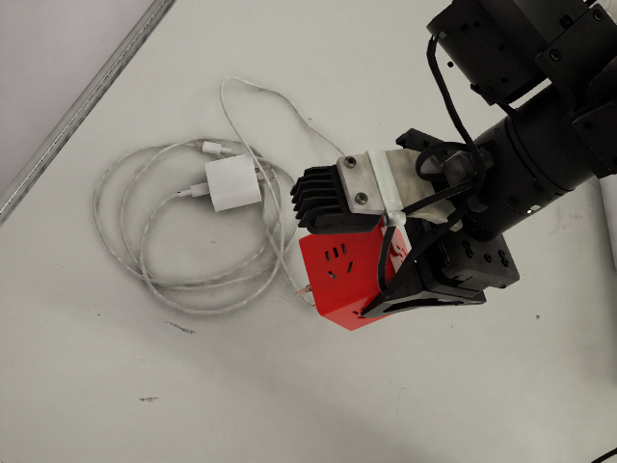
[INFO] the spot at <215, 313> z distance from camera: 59.6 cm.
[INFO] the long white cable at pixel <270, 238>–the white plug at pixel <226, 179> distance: 6.4 cm.
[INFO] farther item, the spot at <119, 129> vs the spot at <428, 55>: The spot at <119, 129>.
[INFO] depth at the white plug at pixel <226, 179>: 63.0 cm.
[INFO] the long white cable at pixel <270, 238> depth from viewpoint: 63.0 cm.
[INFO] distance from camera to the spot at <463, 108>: 71.2 cm.
